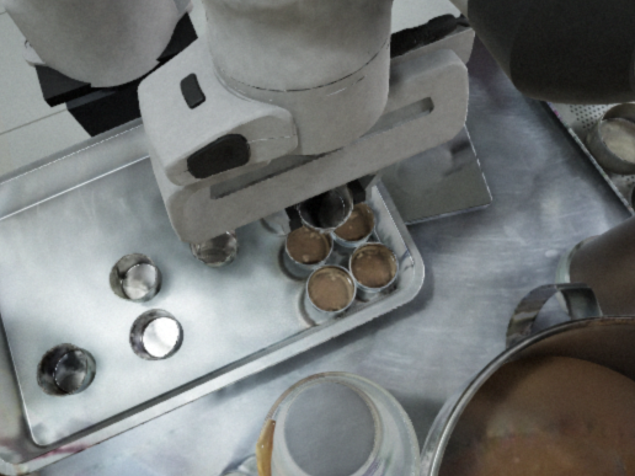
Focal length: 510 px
Tell me how far it is between the filled small cup at x=374, y=272 and the small empty cup at x=134, y=279. In centimeters, please.
Answer: Around 21.7 cm
Please give distance of the surface at x=532, y=4 from the surface at x=143, y=198. In centimeters, please.
Answer: Around 41.5 cm
Depth to the small empty cup at x=134, y=279, please. In centimeters, please.
Answer: Around 46.5 cm
